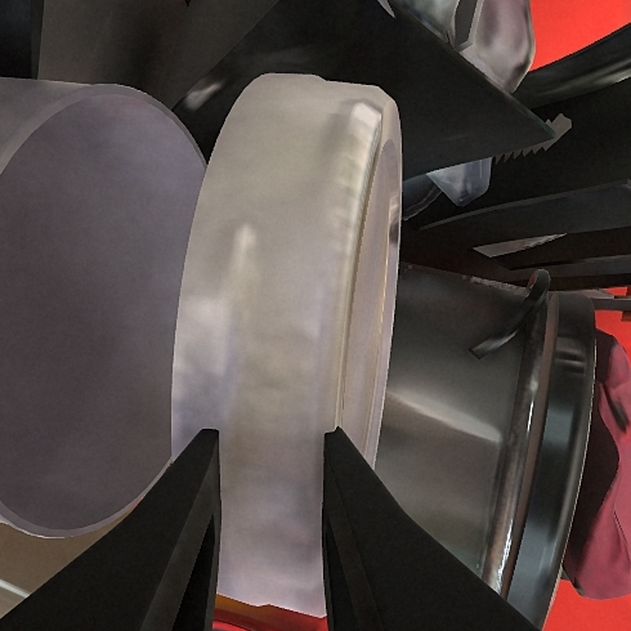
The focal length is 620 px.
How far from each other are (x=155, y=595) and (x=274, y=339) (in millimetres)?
49

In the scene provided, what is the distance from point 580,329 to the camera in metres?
0.319

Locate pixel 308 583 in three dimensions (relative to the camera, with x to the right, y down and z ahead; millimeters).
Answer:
(-1, 51, 119)

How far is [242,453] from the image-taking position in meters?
0.107

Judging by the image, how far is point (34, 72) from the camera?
0.162 m

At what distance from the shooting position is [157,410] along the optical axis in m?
0.225

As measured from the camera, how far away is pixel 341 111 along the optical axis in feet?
0.395

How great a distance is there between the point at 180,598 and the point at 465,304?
285mm

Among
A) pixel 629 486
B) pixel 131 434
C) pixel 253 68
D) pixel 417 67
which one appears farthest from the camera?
pixel 629 486

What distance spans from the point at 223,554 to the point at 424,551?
6.0 centimetres

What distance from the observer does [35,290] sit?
0.245 metres

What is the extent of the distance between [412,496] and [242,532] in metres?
0.208

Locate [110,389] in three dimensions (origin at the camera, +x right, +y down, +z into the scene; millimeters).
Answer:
(-77, 28, 231)

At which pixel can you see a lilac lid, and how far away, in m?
(317, 173), 0.110 m

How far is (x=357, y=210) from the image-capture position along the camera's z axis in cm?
10.9

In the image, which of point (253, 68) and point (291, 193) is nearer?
point (291, 193)

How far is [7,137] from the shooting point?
0.412 ft

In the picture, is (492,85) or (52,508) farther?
(492,85)
